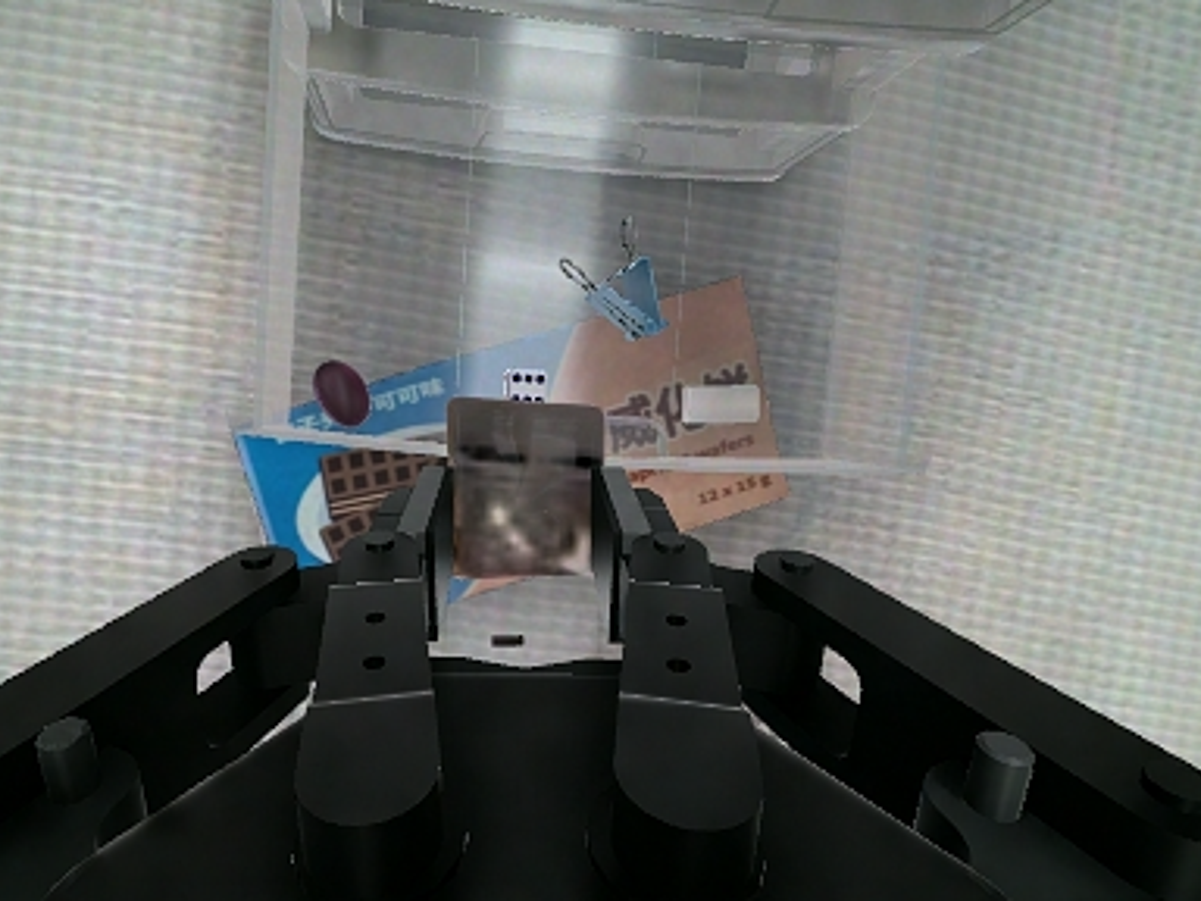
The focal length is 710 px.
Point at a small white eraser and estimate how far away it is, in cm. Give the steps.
Position in the image: (736, 408)
Endpoints: (681, 403), (760, 403)
Span in pixels = 760 - 681 = 79 px
True span ≈ 2.8 cm
Distance from the camera = focal length * true span / span in pixels = 710 * 2.8 / 79 = 25.2 cm
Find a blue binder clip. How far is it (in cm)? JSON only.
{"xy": [639, 320], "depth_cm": 22.9}
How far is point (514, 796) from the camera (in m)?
0.067
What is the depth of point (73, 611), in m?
0.315
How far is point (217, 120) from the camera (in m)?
0.304
